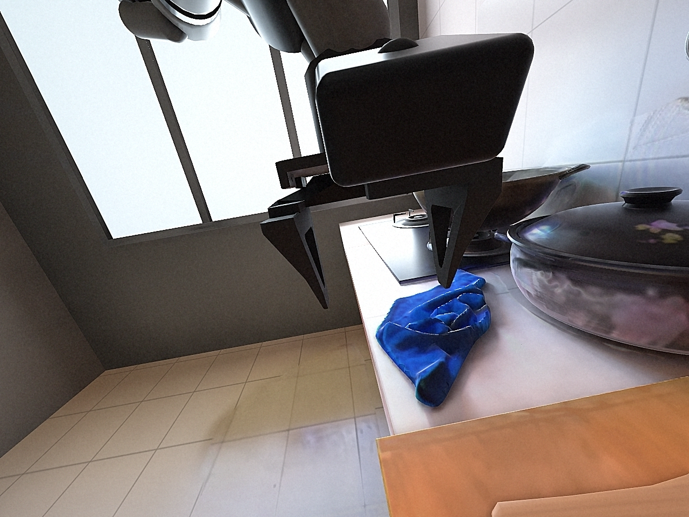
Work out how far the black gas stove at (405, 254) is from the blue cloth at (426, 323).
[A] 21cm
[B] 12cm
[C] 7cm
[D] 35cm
[D] 35cm
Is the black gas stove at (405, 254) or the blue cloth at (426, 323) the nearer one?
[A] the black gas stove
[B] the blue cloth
[B] the blue cloth
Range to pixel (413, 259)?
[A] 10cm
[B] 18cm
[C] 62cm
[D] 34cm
[C] 62cm
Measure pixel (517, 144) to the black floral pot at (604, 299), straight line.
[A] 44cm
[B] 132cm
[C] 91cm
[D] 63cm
[D] 63cm
